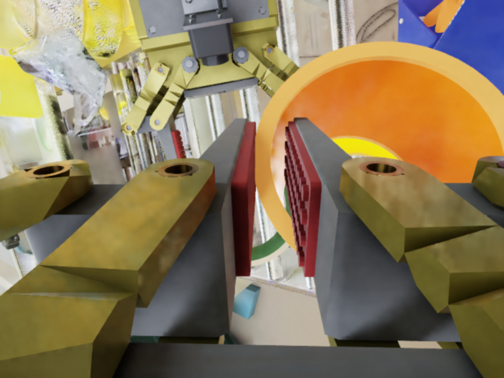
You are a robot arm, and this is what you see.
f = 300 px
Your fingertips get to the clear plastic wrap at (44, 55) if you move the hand 10in to the left, 1in up and 11in forward.
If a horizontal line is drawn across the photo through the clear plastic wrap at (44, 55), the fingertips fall below it.
